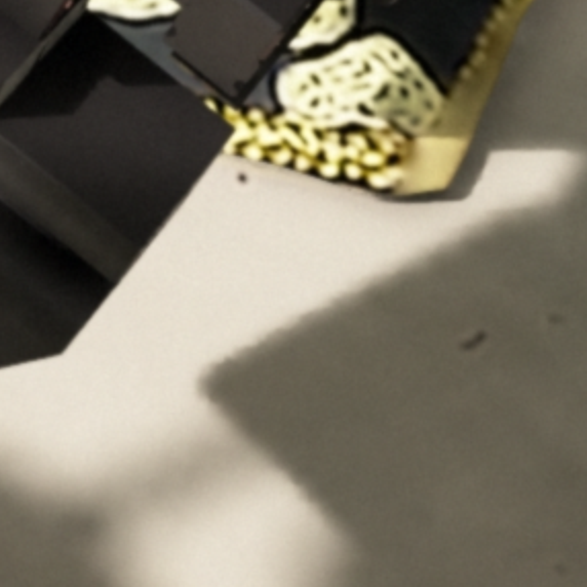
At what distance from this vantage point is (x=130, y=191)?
237 mm

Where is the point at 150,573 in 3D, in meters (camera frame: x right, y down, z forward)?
(-0.022, 0.043, 0.373)

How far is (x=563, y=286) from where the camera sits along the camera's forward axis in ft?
1.364

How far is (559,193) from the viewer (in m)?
0.430

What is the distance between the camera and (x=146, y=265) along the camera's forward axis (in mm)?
412

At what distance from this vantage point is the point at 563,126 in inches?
17.34

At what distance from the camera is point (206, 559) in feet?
1.231

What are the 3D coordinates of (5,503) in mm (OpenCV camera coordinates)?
(-45, 33, 379)

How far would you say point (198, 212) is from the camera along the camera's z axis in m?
0.421

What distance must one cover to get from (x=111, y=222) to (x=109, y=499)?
152mm

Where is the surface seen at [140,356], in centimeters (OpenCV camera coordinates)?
(-2.5, 1.0, 40.0)

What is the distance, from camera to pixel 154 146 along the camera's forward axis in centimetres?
24.1

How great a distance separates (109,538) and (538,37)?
0.458ft

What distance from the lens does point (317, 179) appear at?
0.428 m
